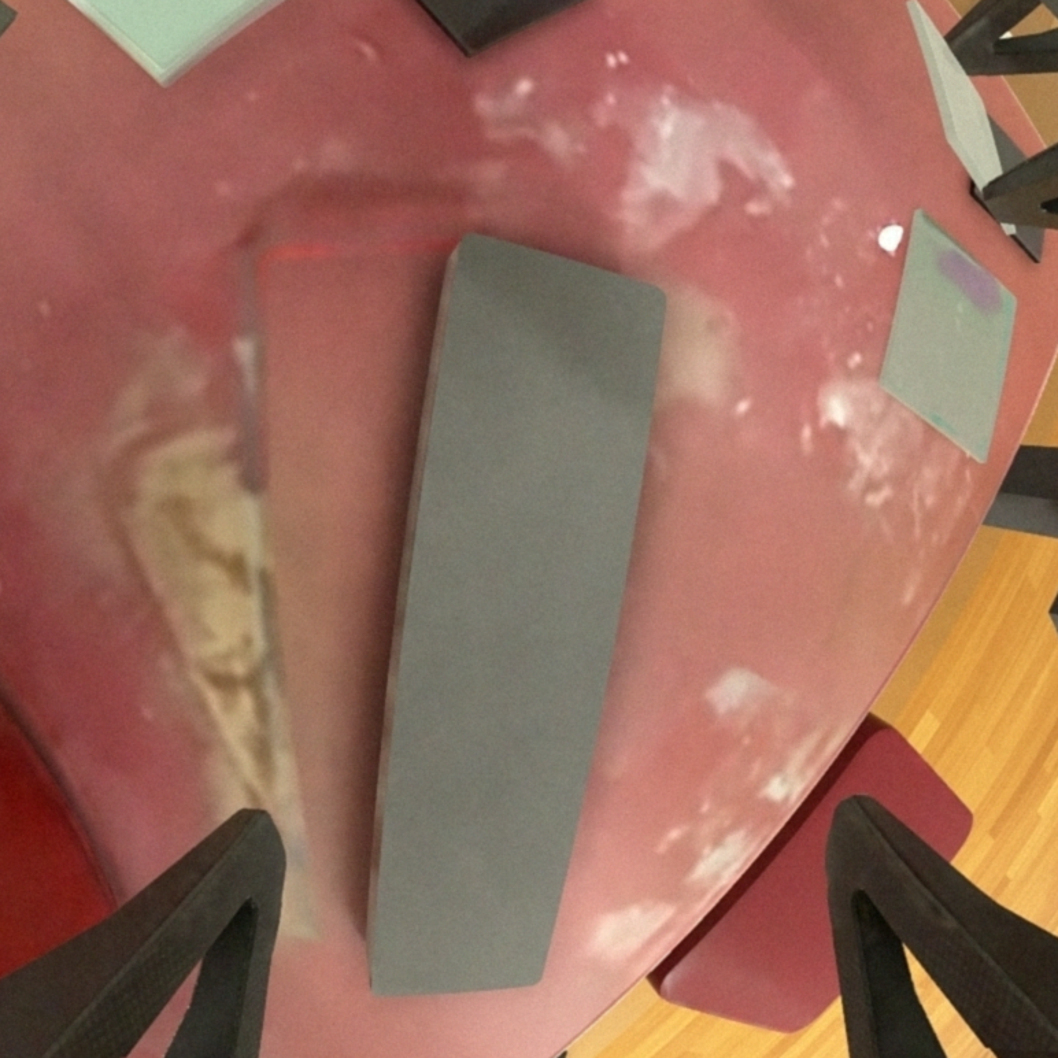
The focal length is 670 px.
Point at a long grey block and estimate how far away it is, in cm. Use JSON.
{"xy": [451, 890], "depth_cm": 15.9}
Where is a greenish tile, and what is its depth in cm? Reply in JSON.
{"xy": [932, 366], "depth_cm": 20.3}
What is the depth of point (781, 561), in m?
0.20
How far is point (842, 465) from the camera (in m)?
0.20
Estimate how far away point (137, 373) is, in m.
0.14
